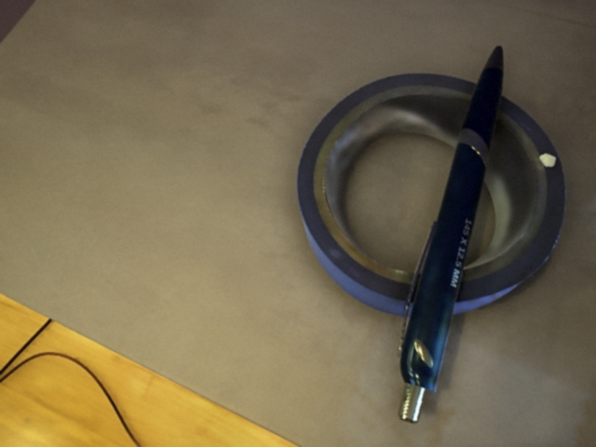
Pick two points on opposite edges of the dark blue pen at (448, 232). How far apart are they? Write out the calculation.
Real span ~ 1.3 cm
Endpoints: (430, 228), (471, 238)
Apparent span = sqrt((471 - 430)**2 + (238 - 228)**2) = 42 px
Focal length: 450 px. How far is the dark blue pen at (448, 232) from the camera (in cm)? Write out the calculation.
Depth = focal length * real span / apparent span = 450 * 1.3 / 42 = 13.9 cm
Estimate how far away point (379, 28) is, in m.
0.22
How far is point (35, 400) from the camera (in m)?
0.93
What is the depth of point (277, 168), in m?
0.20
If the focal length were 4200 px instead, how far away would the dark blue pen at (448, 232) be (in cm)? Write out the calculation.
Depth = focal length * real span / apparent span = 4200 * 1.3 / 42 = 130.0 cm
